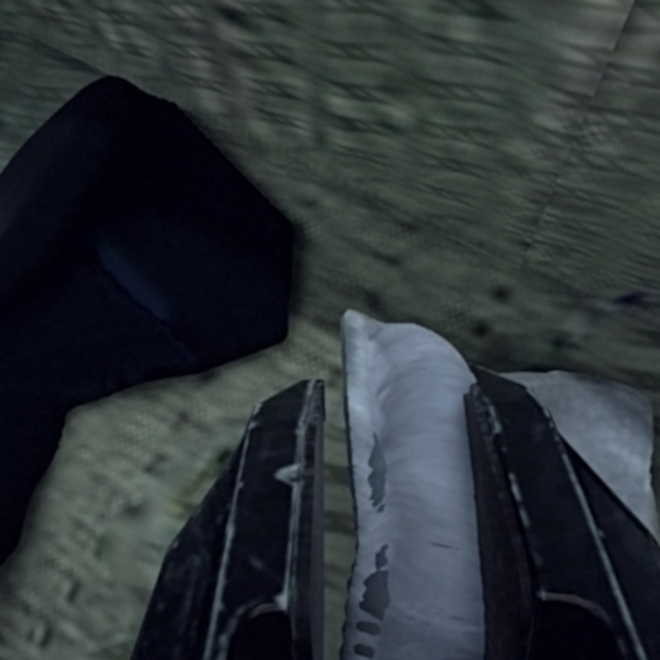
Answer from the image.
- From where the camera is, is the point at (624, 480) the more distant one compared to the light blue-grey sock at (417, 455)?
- yes
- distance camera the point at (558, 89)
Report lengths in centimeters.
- 12 centimeters
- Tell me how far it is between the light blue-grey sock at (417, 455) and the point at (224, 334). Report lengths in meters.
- 0.08 meters
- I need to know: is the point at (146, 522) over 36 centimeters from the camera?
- no
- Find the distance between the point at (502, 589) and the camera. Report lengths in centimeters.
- 7 centimeters
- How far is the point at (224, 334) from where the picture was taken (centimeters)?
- 16 centimeters
